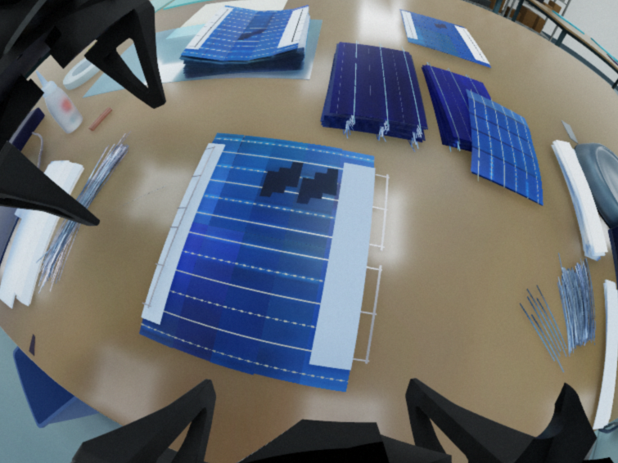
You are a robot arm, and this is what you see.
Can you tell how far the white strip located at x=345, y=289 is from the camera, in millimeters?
201mm.
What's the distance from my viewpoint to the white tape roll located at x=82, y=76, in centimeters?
35.0cm.
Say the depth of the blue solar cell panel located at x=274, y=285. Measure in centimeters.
20.3cm.
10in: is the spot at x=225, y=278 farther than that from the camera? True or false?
False.
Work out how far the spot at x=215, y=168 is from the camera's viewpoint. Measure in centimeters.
25.0cm.
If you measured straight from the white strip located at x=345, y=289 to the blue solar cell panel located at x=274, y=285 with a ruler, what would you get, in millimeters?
55mm.
